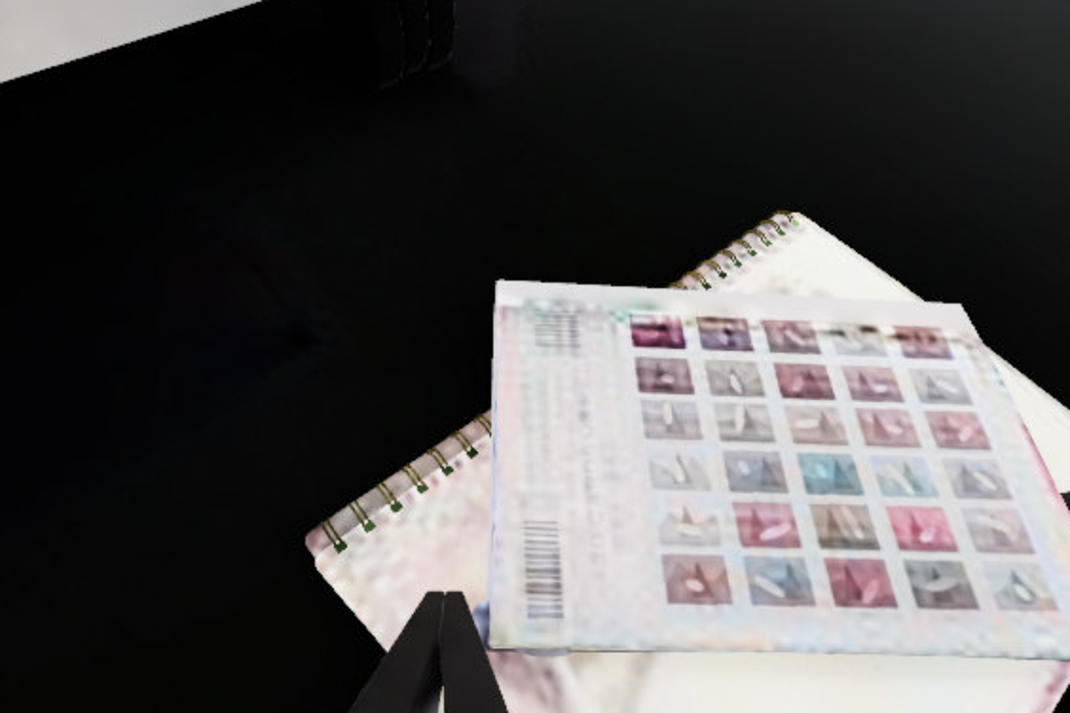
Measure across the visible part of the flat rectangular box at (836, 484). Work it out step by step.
Actual size ≈ 14.7 cm
Endpoints: (491, 467), (1062, 496)
Apparent size = √((1062 - 491)² + (496 - 467)²) = 572 px
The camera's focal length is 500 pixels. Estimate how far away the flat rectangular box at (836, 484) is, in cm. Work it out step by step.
Depth = focal length · actual size / apparent size = 500 · 14.7 / 572 = 12.8 cm
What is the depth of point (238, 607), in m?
0.13
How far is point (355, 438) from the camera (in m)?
0.15
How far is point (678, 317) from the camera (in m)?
0.15
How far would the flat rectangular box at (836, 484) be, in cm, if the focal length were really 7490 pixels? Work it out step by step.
Depth = focal length · actual size / apparent size = 7490 · 14.7 / 572 = 192.5 cm
